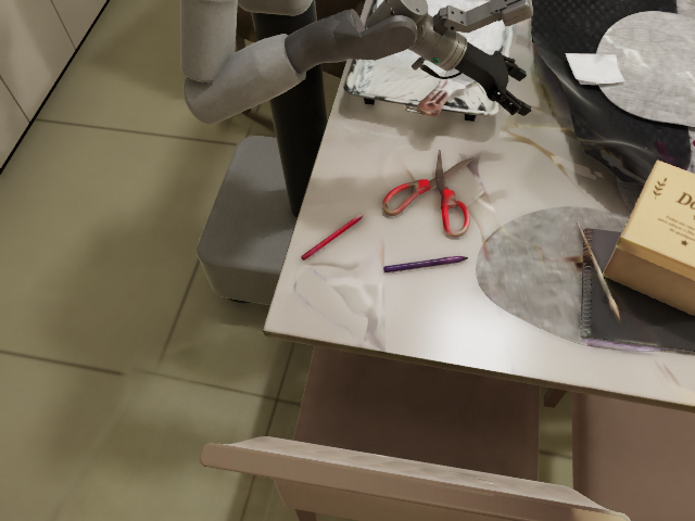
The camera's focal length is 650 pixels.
Identify whichever of point (x=362, y=518) and the cream cardboard box located at (x=658, y=279) lies farther from the camera. Answer in a sentence.
=> Point (x=362, y=518), it's more distant.
What's the camera's distance to the red handled scissors located at (x=446, y=194)? Answer in a sentence.
=> The red handled scissors located at (x=446, y=194) sit about 45.1 inches away.
Say which is nearer to the lens: the black spiral notebook located at (x=644, y=319) or point (x=439, y=462). Answer in a sentence.
=> The black spiral notebook located at (x=644, y=319) is nearer the lens.
Which one is closer to the lens, the grey placemat located at (x=510, y=271) or point (x=311, y=154), in this image? Answer in a sentence.
=> The grey placemat located at (x=510, y=271) is in front.
I need to know which is nearer the camera, point (x=678, y=135) or point (x=598, y=12). Tell me briefly.
=> Point (x=678, y=135), by the look of it.
What's the depth of point (x=202, y=28) in this frame? Answer in a sentence.
=> The depth is 37.8 inches.
How far is the grey placemat located at (x=510, y=271) from the black spiral notebook located at (x=644, y=319)? Answer in a sentence.
=> It's about 8.4 inches.
How much distance separates the camera from point (x=361, y=454)? Tell me briefly.
=> Close to 37.2 inches.
